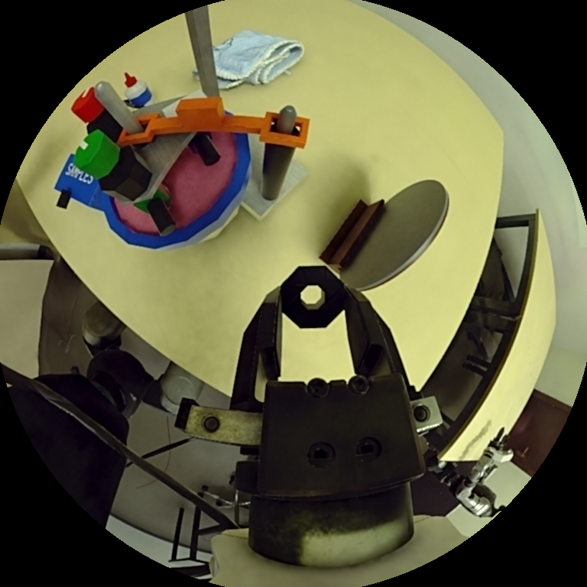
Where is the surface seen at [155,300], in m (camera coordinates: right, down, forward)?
(-0.178, 0.009, 0.228)

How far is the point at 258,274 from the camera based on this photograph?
0.248m

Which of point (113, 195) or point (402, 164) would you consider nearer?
point (113, 195)

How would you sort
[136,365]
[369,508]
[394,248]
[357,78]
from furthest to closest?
[136,365] → [357,78] → [394,248] → [369,508]

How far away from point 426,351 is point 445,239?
0.204 meters

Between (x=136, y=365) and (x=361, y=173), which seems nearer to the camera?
(x=361, y=173)

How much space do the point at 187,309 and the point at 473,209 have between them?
1.855 ft

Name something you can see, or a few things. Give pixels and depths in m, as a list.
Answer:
- blue folded towel (239, 64): 0.158 m
- link (190, 108): 0.071 m
- black octagonal ring (296, 281): 0.108 m
- rack (343, 238): 0.255 m

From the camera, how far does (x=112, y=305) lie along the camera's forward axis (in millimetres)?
215

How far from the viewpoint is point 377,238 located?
0.632ft

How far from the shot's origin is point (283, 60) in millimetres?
195

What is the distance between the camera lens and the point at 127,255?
0.212 m

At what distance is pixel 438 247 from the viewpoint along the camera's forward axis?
292 mm

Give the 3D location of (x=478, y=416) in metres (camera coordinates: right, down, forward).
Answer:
(0.641, 0.426, 0.424)

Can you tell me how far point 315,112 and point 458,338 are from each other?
1867mm

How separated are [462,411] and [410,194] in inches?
30.65

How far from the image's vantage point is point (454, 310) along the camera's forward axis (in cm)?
31.7

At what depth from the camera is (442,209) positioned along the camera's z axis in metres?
0.116
